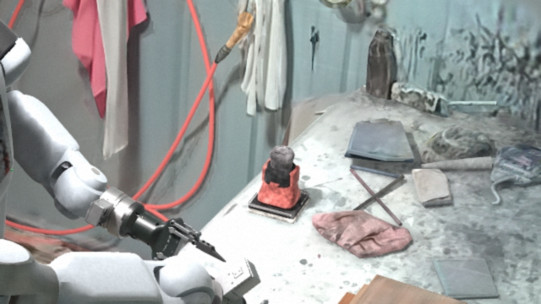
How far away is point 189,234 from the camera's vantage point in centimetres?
312.4

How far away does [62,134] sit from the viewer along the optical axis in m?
3.231

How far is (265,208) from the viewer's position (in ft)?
11.802

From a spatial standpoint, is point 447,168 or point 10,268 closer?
point 10,268

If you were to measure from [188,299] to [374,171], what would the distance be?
124.8cm

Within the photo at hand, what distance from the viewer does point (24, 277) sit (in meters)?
2.370

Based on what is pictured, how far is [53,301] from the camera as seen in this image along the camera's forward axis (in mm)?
2428

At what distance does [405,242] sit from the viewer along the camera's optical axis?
3.529 meters

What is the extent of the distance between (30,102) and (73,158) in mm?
149

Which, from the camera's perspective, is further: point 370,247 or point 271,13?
point 271,13

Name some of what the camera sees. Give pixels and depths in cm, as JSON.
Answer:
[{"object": "white strips", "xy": [273, 20], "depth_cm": 405.6}, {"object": "pink rag", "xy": [343, 225], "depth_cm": 354.1}, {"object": "blue-grey panel", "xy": [373, 142], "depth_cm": 378.7}, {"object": "beige block", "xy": [424, 180], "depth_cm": 373.4}]

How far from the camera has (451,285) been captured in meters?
3.415

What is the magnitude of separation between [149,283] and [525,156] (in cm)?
146.9

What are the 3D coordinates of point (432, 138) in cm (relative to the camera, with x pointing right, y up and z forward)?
(35.7, 3.1, 386.4)

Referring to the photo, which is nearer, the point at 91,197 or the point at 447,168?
the point at 91,197

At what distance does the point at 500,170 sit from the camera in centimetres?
375.9

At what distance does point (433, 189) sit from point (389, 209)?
0.124 meters

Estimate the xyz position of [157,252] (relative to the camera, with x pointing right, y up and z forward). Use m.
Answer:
(-0.203, -0.180, 3.151)
